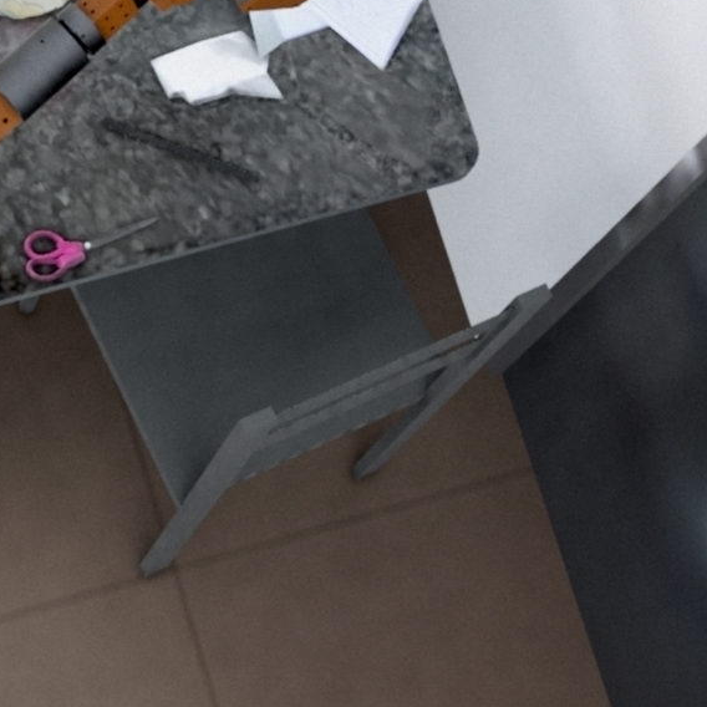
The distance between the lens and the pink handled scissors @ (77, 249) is 9.0 ft.
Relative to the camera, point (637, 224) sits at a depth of 9.7 ft.
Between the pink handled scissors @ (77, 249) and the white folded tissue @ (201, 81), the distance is 0.8 ft.
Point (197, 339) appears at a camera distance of 10.0 ft.
